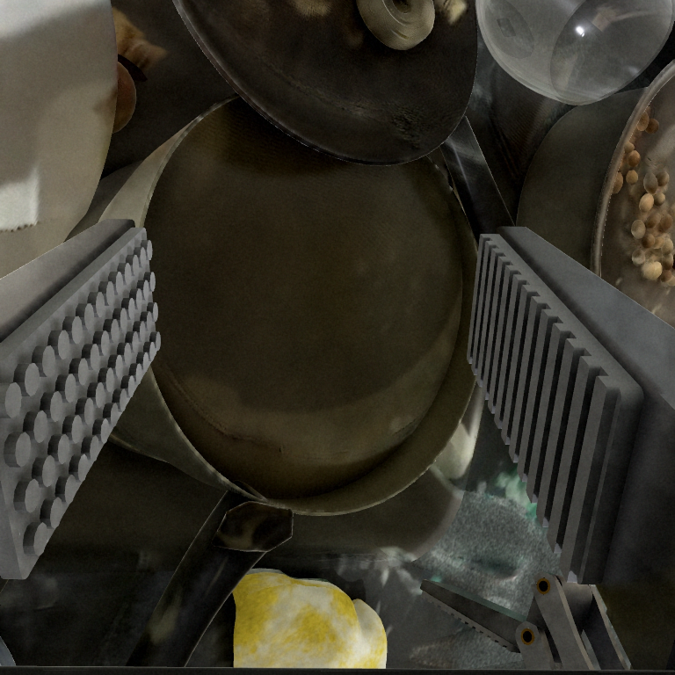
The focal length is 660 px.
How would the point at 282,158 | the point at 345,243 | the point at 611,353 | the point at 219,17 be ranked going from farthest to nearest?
the point at 345,243 → the point at 282,158 → the point at 219,17 → the point at 611,353

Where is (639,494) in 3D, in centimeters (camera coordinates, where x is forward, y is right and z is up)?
(5.7, 2.6, -1.3)

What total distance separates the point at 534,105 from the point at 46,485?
424 millimetres

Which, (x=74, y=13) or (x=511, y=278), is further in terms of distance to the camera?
(x=74, y=13)

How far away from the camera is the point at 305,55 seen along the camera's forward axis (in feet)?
0.959

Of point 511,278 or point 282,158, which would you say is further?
point 282,158

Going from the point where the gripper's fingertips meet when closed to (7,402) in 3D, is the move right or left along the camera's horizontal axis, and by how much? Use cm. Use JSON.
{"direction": "left", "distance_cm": 2.5}

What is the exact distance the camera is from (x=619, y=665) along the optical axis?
10.10 inches

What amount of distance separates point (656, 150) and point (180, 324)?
0.295 metres

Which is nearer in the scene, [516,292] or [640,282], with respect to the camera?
[516,292]

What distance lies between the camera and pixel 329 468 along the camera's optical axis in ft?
1.092

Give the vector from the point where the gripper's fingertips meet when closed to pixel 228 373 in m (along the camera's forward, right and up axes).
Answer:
(0.183, -0.045, -0.023)

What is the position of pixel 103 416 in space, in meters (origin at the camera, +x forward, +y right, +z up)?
(0.085, -0.030, -0.010)

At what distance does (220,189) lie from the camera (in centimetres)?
27.9

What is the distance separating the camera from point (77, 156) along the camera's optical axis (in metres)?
0.354

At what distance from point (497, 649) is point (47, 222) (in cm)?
40.7

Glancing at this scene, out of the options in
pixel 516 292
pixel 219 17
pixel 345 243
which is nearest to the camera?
pixel 516 292

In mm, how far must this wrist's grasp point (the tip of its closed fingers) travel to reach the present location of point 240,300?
187

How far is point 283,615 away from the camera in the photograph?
0.322m

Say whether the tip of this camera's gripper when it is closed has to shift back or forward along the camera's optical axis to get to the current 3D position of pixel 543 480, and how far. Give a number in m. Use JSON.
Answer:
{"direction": "back", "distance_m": 0.038}

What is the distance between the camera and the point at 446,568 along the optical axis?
42.5 cm

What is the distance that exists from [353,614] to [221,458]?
12.0 cm

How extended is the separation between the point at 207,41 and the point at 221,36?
0.018m

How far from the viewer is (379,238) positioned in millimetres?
335

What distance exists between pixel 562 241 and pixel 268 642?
10.75 inches

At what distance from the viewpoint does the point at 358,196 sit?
1.063ft

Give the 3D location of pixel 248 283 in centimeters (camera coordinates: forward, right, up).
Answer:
(29.3, -4.0, 2.4)
